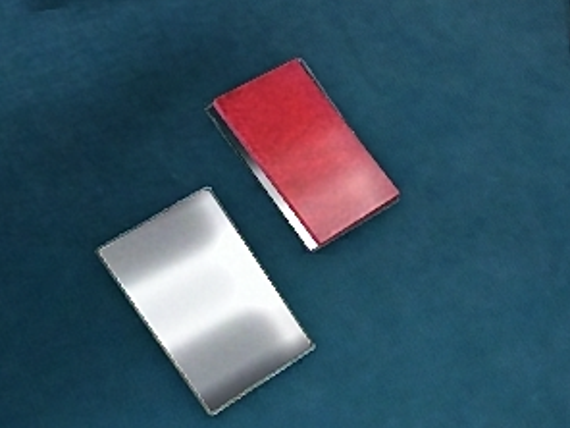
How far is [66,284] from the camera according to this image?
0.457 meters

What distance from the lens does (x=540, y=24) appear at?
22.42 inches

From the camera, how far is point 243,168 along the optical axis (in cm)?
49.7

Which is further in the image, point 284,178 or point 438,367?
point 284,178

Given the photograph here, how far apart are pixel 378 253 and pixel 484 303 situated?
0.259 feet

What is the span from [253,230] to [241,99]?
89 millimetres

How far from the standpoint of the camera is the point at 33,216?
47.2 cm

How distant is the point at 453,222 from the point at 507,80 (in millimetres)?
128

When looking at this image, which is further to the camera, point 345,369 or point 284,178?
point 284,178

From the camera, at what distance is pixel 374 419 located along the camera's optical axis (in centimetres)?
44.1

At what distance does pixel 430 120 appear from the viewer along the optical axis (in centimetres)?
52.6

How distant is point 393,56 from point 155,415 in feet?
0.981

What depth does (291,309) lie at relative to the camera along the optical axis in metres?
0.463

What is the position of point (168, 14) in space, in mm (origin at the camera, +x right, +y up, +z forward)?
(-77, 135, 536)

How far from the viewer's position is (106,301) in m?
0.455

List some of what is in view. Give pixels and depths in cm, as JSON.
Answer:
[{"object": "red box", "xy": [326, 178], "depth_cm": 48.9}]

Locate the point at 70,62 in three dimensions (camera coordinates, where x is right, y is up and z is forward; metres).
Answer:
(-0.136, 0.096, 0.514)
